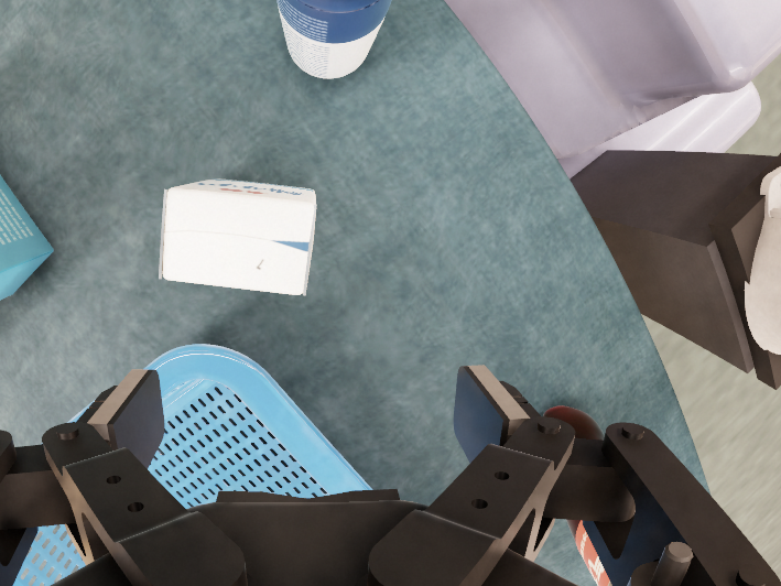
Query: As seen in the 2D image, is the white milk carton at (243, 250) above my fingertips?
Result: yes
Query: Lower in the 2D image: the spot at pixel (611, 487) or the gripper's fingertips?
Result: the spot at pixel (611, 487)
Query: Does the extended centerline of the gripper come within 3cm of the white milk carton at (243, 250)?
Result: no
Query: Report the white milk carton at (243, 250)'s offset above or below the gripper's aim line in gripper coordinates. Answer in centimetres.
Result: 3.0cm up
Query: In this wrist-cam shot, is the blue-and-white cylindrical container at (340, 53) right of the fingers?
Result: yes
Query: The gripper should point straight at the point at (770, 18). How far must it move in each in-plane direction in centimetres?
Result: 34.8cm to the right and 21.3cm up
